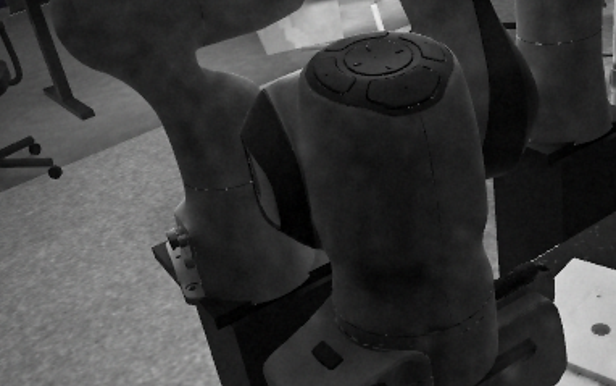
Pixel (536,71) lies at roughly 1.018m from the camera.
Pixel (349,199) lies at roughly 0.345m from the camera.
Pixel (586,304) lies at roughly 0.736m from the camera.
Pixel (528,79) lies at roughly 0.444m from the camera.
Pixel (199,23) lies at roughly 0.719m from the camera.
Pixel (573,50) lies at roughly 0.988m from the camera.
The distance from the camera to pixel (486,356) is 0.398m.
